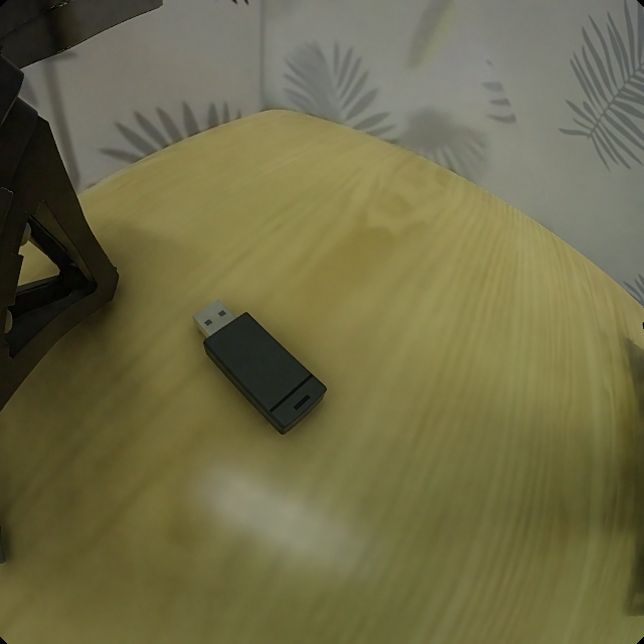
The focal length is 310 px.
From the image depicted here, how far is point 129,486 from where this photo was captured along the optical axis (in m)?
0.072

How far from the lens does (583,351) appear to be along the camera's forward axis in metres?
0.140

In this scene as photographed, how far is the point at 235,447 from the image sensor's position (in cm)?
8.7

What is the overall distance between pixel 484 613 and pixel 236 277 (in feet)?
0.528

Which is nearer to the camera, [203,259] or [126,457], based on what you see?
[126,457]

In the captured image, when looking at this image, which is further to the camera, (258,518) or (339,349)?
(339,349)

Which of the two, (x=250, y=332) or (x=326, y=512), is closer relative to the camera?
(x=326, y=512)

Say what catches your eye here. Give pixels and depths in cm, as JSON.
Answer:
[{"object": "black usb drive", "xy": [237, 359], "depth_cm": 9.4}]

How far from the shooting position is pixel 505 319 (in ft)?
0.462

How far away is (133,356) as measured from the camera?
0.096 metres

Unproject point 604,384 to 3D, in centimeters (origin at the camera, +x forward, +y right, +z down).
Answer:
(12.8, 16.8, 3.8)

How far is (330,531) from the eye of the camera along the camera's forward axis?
0.250 feet

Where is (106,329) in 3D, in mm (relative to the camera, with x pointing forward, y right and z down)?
(100, -83, 3)

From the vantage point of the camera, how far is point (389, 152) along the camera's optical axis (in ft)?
0.789

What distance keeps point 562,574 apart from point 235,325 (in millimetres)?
164

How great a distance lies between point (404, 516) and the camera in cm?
8.1

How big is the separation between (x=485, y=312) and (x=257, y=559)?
0.143m

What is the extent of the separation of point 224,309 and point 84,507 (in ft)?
0.277
